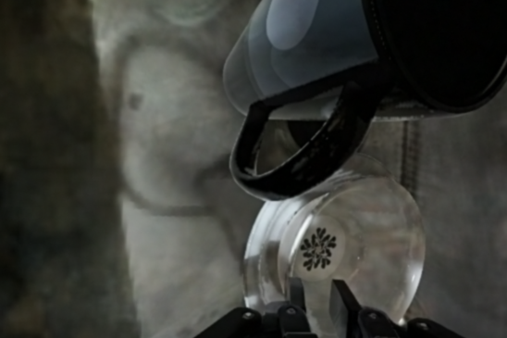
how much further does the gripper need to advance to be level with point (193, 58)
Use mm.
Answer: 63
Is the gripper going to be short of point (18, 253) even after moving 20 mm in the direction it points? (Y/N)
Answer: N
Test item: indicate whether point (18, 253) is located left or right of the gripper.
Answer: left
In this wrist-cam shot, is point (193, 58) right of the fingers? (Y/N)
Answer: N
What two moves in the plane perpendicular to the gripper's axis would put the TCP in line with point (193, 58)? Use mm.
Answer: left 82, up 150
